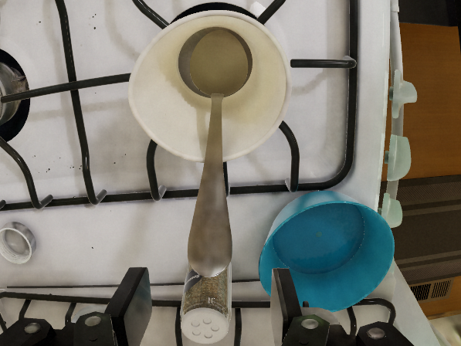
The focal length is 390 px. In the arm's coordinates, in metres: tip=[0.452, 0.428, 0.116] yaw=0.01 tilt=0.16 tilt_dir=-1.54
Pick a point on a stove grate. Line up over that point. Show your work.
Stove grate: at (22, 296)
Where the gripper would land: (215, 224)
Offset right in the image ≈ -0.223 m
Offset up in the image ≈ -0.154 m
Image right, in the arm's axes = (cos(yaw), sin(yaw)) = (cos(0.01), sin(0.01)) = (1.000, 0.010)
Image up, in the arm's axes = (-sin(yaw), cos(yaw)) = (-0.010, 1.000)
Move = offset right * image right + offset up * image up = -0.223 * (1.000, 0.010) + (-0.154) * (-0.010, 1.000) = (-0.221, -0.156) m
Target = tip + move = (0.452, 0.428) + (-0.221, -0.156) = (0.231, 0.272) m
Length of the move = sqrt((-0.221)^2 + (-0.156)^2) = 0.271 m
Lined up before the move (within 0.02 m)? 0.271 >= 0.02, so no
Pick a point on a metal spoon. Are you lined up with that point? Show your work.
Metal spoon: at (222, 49)
Where the gripper would land: (215, 224)
Offset right in the image ≈ 0.001 m
Offset up in the image ≈ 0.079 m
Image right, in the arm's axes = (cos(yaw), sin(yaw)) = (cos(0.01), sin(0.01)) = (1.000, 0.010)
Image up, in the arm's axes = (-sin(yaw), cos(yaw)) = (-0.010, 1.000)
Move = offset right * image right + offset up * image up = 0.001 * (1.000, 0.010) + 0.079 * (-0.010, 1.000) = (0.000, 0.079) m
Target = tip + move = (0.452, 0.428) + (0.000, 0.079) = (0.452, 0.507) m
Length of the move = sqrt(0.000^2 + 0.079^2) = 0.079 m
Lined up (within 0.02 m)? 0.079 >= 0.02, so no
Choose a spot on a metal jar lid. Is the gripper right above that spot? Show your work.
Metal jar lid: at (7, 240)
Where the gripper would land: (215, 224)
Offset right in the image ≈ -0.234 m
Offset up in the image ≈ -0.097 m
Image right, in the arm's axes = (cos(yaw), sin(yaw)) = (cos(0.01), sin(0.01)) = (1.000, 0.010)
Image up, in the arm's axes = (-sin(yaw), cos(yaw)) = (-0.010, 1.000)
Move = offset right * image right + offset up * image up = -0.234 * (1.000, 0.010) + (-0.097) * (-0.010, 1.000) = (-0.233, -0.099) m
Target = tip + move = (0.452, 0.428) + (-0.233, -0.099) = (0.219, 0.329) m
Length of the move = sqrt((-0.233)^2 + (-0.099)^2) = 0.253 m
Lined up (within 0.02 m)? 0.253 >= 0.02, so no
